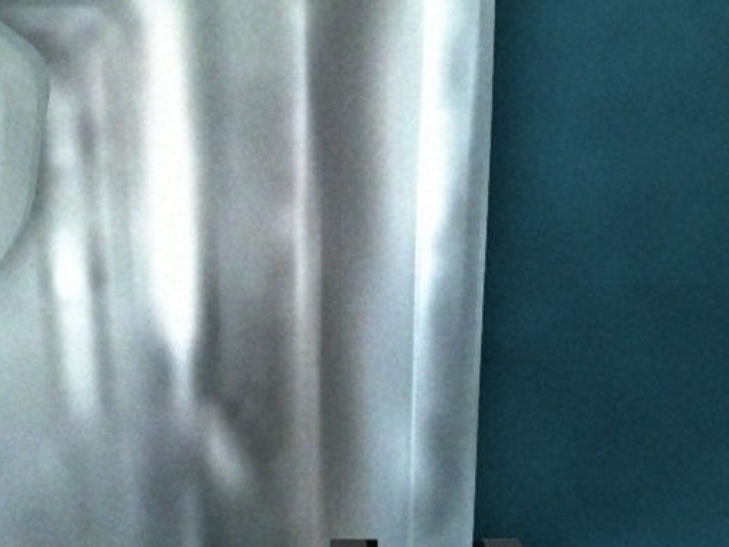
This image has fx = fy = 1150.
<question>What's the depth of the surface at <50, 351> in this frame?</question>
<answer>Around 166 millimeters.</answer>
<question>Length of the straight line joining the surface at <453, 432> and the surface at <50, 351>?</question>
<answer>Around 60 millimeters.</answer>
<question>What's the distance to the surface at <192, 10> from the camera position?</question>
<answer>Around 154 millimeters.</answer>
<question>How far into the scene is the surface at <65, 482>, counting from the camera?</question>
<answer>Around 172 millimeters.</answer>
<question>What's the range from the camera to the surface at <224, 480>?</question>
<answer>Around 173 millimeters.</answer>
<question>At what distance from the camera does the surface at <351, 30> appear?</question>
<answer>Around 152 millimeters.</answer>
